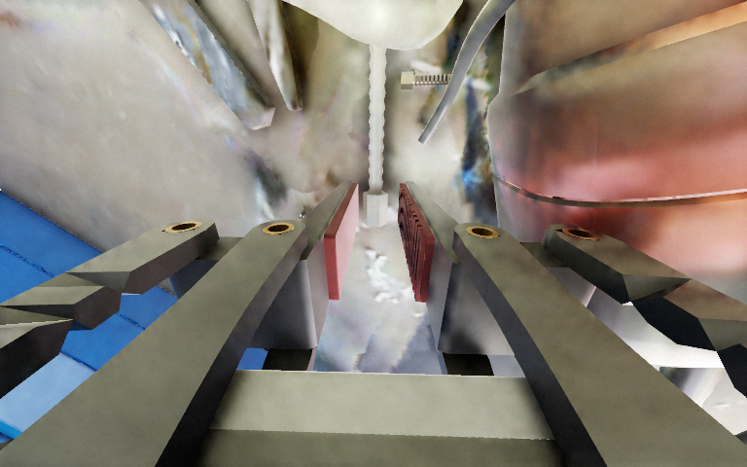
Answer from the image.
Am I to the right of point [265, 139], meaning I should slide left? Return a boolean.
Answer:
true
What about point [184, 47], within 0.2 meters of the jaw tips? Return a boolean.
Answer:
true
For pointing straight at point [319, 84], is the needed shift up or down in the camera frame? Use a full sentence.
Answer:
To line up on point [319, 84], the camera view shows the gripper should go up.
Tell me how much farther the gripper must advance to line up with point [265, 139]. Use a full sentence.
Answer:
Measured along the approach axis, the fingertips are short of point [265, 139] by 0.022 meters.
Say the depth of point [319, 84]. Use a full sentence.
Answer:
The camera depth at point [319, 84] is 0.115 meters.
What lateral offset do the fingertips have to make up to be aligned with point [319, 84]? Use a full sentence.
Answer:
The lateral shift required before the jaws line up with point [319, 84] is 0.030 meters to the left.
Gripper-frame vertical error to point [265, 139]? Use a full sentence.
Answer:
In the gripper's own frame, the vertical correction needed to align with point [265, 139] is 0.031 meters up.
